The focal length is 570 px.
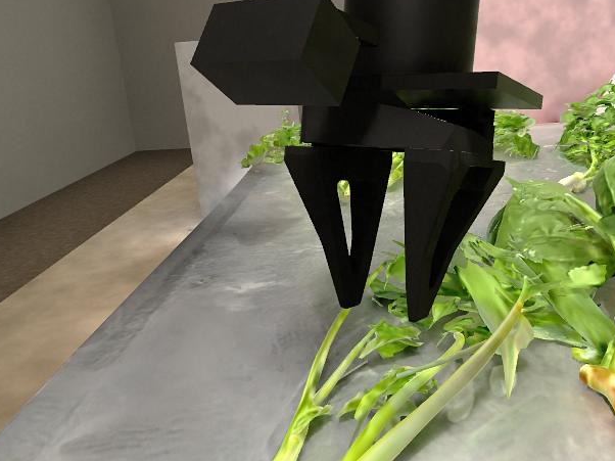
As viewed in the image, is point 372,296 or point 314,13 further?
point 372,296

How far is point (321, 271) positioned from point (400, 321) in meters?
0.083

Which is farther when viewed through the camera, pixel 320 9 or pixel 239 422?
pixel 239 422

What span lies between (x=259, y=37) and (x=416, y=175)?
82 mm

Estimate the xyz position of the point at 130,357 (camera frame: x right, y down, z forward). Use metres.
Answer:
(-0.088, 0.063, 0.282)

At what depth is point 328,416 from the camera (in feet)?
0.742

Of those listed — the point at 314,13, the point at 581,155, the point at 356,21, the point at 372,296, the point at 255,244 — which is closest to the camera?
the point at 314,13

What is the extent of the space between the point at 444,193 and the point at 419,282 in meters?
0.043

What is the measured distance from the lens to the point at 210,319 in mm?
314

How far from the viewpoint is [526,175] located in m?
0.545

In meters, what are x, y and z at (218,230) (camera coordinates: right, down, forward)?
(-0.072, 0.000, 0.460)

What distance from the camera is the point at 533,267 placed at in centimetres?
27.4

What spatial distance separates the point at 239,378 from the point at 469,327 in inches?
4.55

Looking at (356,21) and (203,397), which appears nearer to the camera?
(356,21)

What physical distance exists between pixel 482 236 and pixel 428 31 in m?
0.214

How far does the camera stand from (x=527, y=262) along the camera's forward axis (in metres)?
0.276

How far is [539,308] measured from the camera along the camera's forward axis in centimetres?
26.0

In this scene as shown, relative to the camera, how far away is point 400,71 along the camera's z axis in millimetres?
220

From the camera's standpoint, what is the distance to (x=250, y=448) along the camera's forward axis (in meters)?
0.212

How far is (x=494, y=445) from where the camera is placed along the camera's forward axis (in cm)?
20.3

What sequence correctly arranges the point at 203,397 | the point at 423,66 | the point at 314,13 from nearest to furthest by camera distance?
the point at 314,13 → the point at 423,66 → the point at 203,397

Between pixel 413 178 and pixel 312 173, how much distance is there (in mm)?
45

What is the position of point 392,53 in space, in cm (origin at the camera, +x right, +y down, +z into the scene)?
(3.3, -6.8, 22.0)
